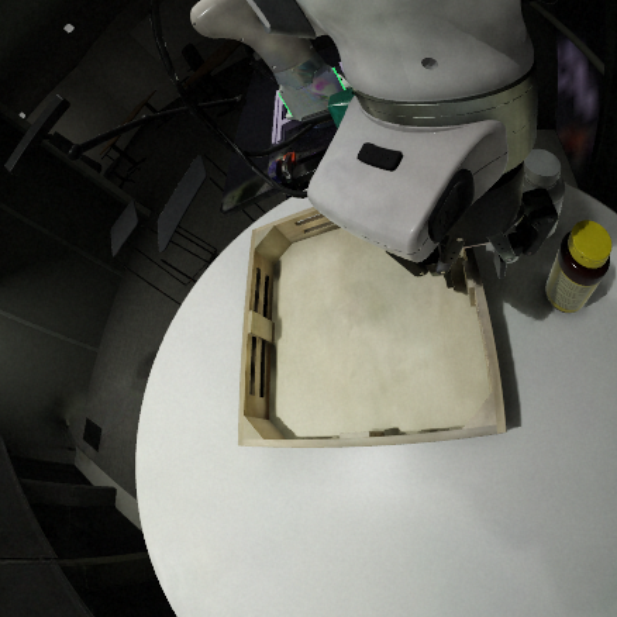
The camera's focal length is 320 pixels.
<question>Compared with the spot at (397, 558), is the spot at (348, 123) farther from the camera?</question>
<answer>no</answer>
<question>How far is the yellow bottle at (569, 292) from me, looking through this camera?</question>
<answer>224 mm</answer>
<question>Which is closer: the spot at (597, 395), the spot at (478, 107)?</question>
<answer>the spot at (478, 107)</answer>
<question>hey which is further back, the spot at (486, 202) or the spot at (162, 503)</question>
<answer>the spot at (162, 503)</answer>
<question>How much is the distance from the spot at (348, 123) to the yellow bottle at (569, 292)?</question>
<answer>251 mm</answer>
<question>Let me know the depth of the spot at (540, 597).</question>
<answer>157 mm</answer>
